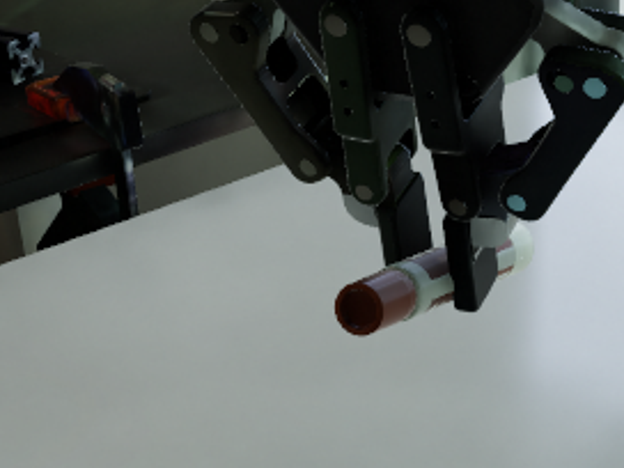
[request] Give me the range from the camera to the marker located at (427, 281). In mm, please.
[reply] Approximately 417 millimeters.
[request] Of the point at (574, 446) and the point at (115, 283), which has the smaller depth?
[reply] The point at (574, 446).
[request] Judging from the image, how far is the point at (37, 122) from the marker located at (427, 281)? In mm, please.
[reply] Approximately 391 millimeters.
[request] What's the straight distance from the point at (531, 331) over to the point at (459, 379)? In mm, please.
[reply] Approximately 47 millimeters.
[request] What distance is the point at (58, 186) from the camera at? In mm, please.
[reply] Approximately 720 millimeters.
